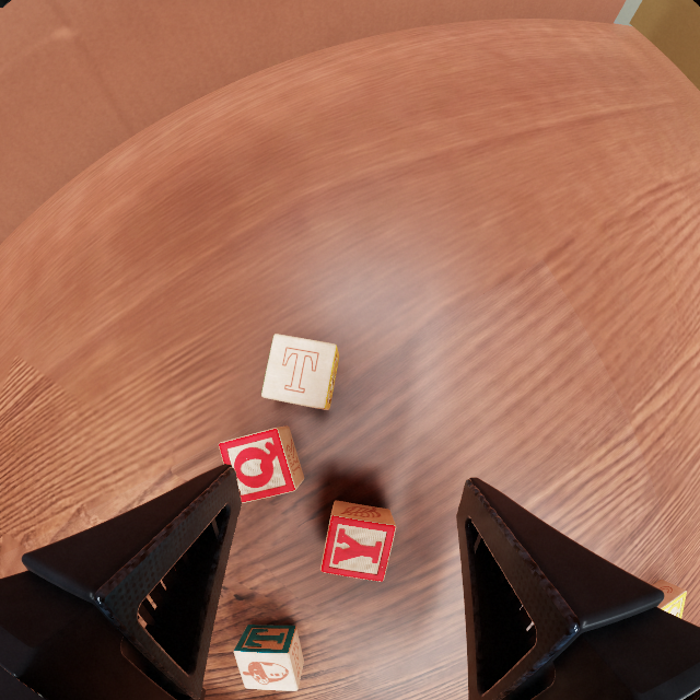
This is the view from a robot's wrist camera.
> How far forward of the tool tip is the alphabet block at [281, 473], along the tool axis in m? Just the number.
0.048
> How far forward of the tool tip is the block at [306, 376], along the tool axis in m? Just the number.
0.070
> How far forward of the tool tip is the point at [585, 92], along the tool axis in m? Just the number.
0.247
> How far forward of the tool tip is the point at [91, 524], along the tool axis in m? Just the number.
0.041
> How far forward of the tool tip is the point at [549, 127], along the tool axis in m? Just the number.
0.207
> what's the in-plane offset to the block at [306, 376] from the tool tip's line
Use m.
left by 0.023; up by 0.009
